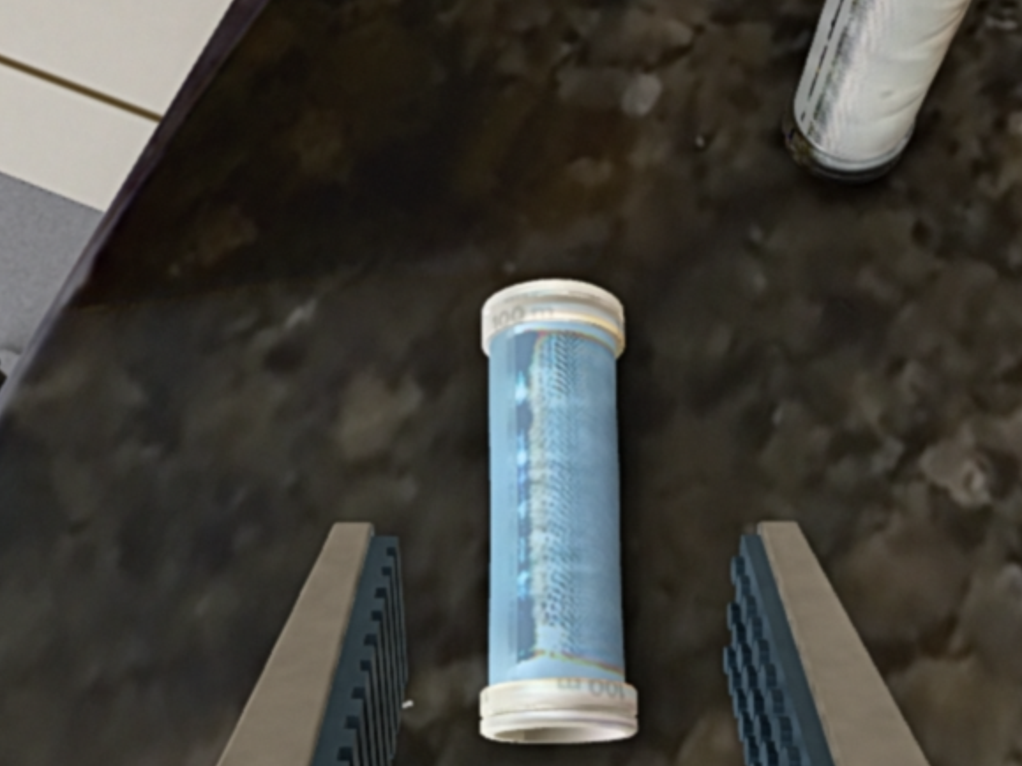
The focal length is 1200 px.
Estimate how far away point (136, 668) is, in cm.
16.9
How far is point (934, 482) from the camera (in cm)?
17.6
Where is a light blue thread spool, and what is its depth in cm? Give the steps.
Pixel: (556, 648)
Opposite edges: (558, 279), (558, 742)
Size in pixels = 742 − 279 = 463 px
Real size ≈ 6.3 cm
Distance from the camera = focal length × real size / size in pixels = 1200 × 6.3 / 463 = 16.3 cm
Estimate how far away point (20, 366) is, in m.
0.182
